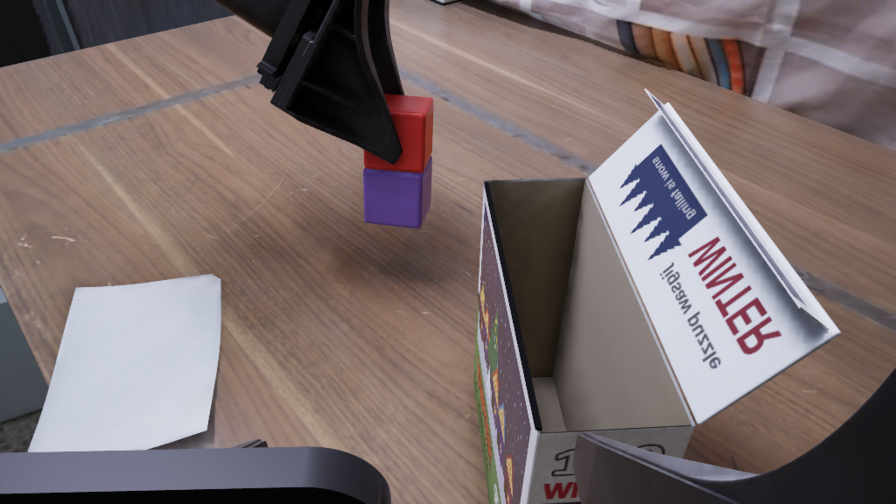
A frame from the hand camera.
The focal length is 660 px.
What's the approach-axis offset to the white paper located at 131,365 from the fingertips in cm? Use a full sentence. Ignoring sideways offset, the white paper located at 131,365 is ahead of the fingertips along the gripper's axis by 22 centimetres.
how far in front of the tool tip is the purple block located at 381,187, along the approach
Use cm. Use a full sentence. The forward offset of the purple block located at 381,187 from the gripper's fingertips along the approach axis is 29 centimetres.
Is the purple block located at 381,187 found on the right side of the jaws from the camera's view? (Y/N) N
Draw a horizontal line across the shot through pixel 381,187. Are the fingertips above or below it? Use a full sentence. The fingertips appear below pixel 381,187 in the shot.
